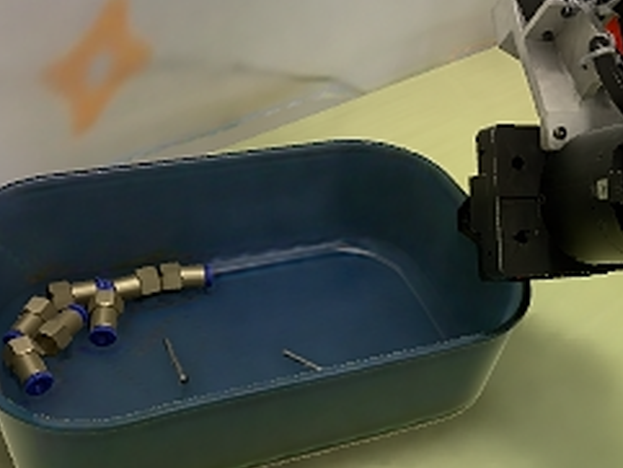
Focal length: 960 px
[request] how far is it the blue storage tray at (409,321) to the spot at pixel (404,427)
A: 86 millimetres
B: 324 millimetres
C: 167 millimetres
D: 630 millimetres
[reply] A
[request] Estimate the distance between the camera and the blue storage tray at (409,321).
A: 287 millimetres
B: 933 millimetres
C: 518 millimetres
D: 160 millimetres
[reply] C
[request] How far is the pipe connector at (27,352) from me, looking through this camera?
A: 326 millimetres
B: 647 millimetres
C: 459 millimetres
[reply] C
